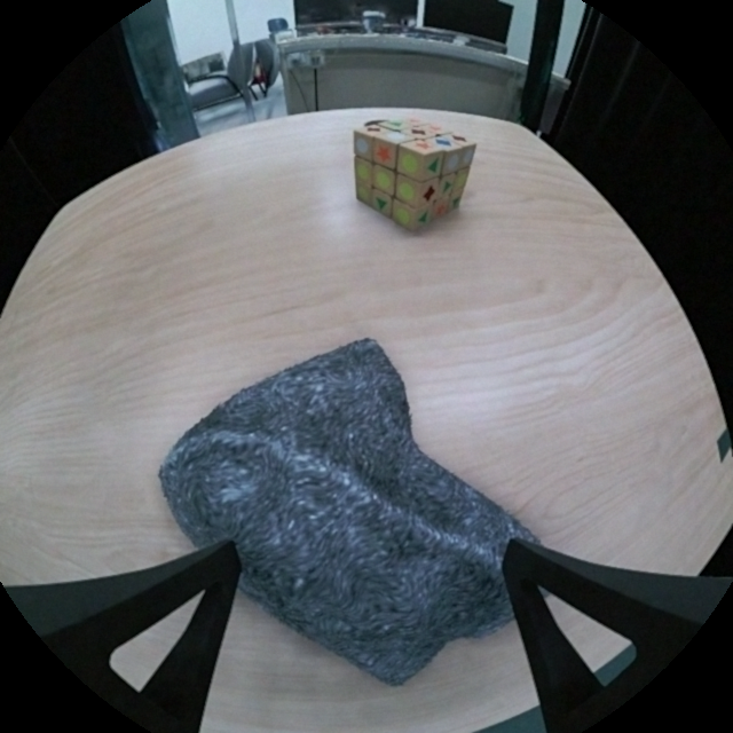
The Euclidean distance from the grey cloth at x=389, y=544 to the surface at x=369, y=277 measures 5.2 inches.
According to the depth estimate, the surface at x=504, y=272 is 6.5 inches from the camera.
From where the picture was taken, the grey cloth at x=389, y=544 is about 3.3 inches away.
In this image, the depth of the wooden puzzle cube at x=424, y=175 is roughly 5.3 inches.
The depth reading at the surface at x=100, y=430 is 4.7 inches.
